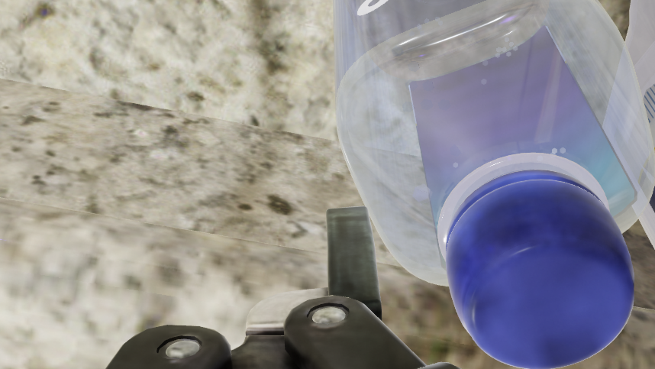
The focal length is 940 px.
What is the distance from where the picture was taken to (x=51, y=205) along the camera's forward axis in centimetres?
27.1

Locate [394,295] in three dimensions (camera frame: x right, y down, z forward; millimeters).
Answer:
(18, 29, 249)

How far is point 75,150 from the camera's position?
0.299m

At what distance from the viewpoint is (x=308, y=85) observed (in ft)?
1.081

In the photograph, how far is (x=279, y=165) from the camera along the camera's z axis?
31.8 cm

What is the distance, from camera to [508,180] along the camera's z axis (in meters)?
0.160

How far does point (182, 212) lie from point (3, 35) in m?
0.097

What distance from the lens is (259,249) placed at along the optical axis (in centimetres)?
25.4

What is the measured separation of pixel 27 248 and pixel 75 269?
0.013m

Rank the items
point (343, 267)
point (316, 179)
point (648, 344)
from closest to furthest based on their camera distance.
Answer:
1. point (343, 267)
2. point (648, 344)
3. point (316, 179)

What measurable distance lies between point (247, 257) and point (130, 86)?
108 millimetres

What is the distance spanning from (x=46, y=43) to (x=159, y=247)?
113mm

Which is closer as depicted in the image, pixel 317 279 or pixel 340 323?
pixel 340 323

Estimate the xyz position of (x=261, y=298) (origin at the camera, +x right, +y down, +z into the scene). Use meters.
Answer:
(-0.017, 0.029, 0.241)

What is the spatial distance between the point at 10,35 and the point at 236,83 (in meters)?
0.078

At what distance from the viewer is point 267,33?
31.9 cm

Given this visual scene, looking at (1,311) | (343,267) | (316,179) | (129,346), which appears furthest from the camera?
(316,179)

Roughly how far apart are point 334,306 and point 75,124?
21.1 cm

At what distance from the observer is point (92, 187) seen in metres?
0.283

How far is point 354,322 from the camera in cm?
11.7

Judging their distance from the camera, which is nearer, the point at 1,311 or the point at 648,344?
the point at 1,311

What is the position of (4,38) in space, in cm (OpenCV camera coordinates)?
(-11.0, -5.0, 32.0)

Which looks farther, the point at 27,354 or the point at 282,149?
the point at 282,149
